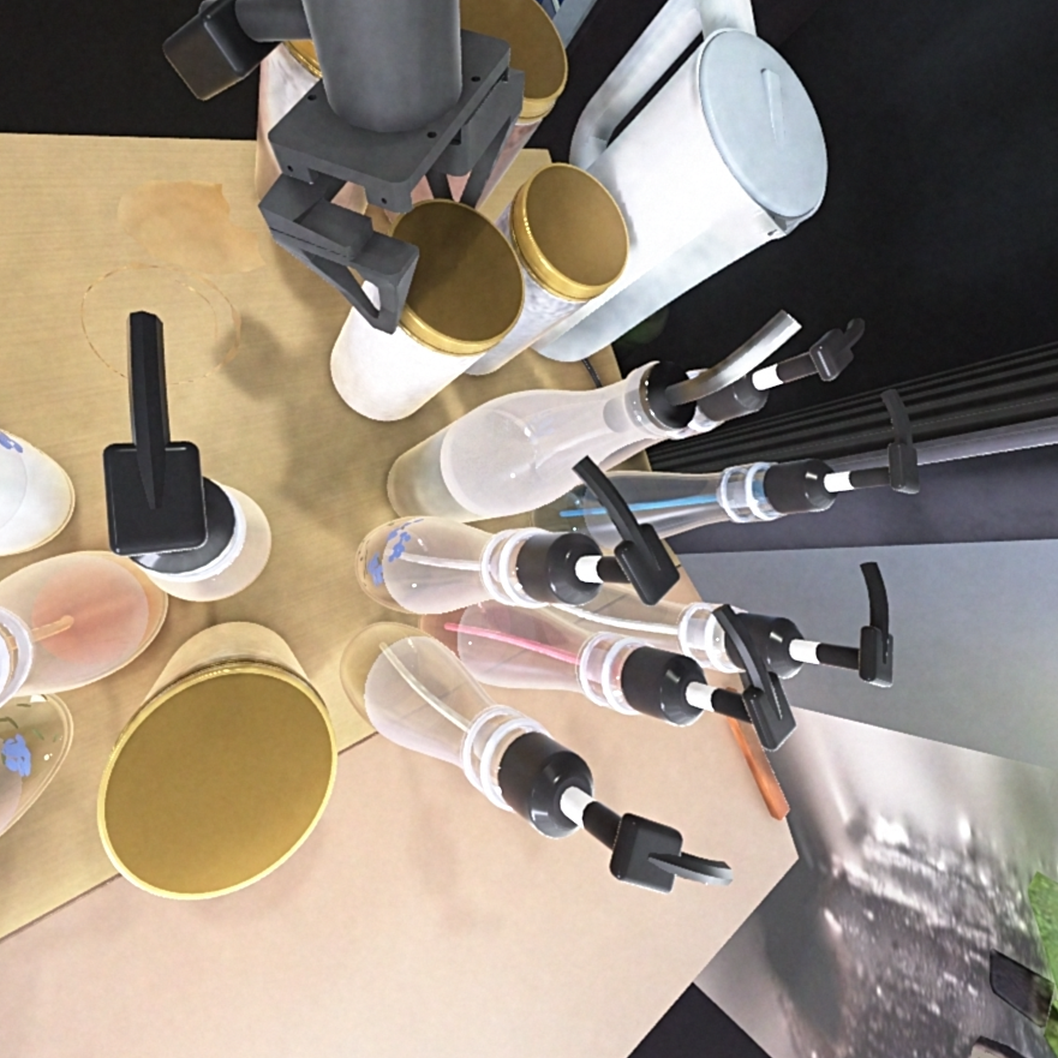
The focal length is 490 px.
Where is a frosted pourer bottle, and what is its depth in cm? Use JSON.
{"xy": [529, 444], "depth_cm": 24.1}
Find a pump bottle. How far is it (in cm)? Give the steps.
Location: (112, 610)
Endpoints: (2, 580), (45, 693)
Span in pixels = √((45 − 2)² + (693 − 580)²) = 121 px
Real span ≈ 5.0 cm
Distance from the camera = focal length × real span / span in pixels = 490 × 5.0 / 121 = 20.2 cm
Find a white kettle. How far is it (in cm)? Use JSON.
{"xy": [755, 145], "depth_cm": 30.1}
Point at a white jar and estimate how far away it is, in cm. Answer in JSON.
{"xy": [386, 390], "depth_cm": 35.7}
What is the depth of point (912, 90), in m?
1.174
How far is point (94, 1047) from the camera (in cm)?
29.9
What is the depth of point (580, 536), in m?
0.192
